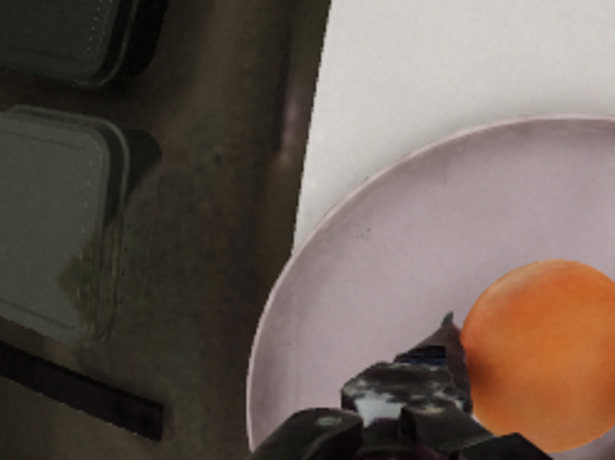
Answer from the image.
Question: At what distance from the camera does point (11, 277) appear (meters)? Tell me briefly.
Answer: Relative to the camera, point (11, 277) sits at a depth of 0.874 m.

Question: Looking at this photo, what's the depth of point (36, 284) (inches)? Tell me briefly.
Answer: The distance between the lens and point (36, 284) is 33.8 in.

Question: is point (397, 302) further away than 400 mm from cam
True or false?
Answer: false

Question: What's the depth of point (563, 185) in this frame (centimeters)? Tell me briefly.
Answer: Relative to the camera, point (563, 185) sits at a depth of 21.5 cm.

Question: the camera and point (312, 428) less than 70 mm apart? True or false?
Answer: false

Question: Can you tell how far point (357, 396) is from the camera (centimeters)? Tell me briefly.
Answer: From where the picture was taken, point (357, 396) is about 12.1 cm away.

